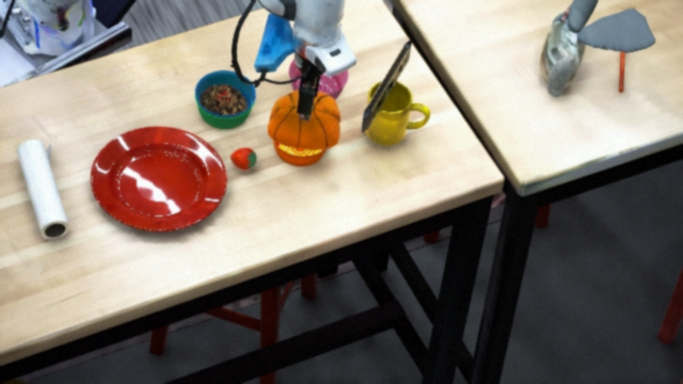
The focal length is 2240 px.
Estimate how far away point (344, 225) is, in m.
4.266
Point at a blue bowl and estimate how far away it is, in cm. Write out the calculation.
Location: (203, 85)
Opposite edges: (195, 94), (255, 94)
Span in the image = 255 - 195 = 60 px
True span ≈ 11.8 cm
Distance from the camera = focal length · true span / span in the image = 2240 · 11.8 / 60 = 440.5 cm
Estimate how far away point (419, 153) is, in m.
4.398
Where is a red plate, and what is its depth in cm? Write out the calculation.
Location: (180, 180)
Opposite edges: (90, 178), (227, 178)
Span in the image = 227 - 90 = 137 px
True span ≈ 25.9 cm
Distance from the camera = focal length · true span / span in the image = 2240 · 25.9 / 137 = 423.5 cm
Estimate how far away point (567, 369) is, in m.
5.267
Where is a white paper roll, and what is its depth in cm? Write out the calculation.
Location: (38, 188)
Opposite edges: (28, 192), (56, 186)
Span in the image = √((56 - 28)² + (192 - 186)²) = 29 px
True span ≈ 5.3 cm
Distance from the camera = focal length · true span / span in the image = 2240 · 5.3 / 29 = 409.4 cm
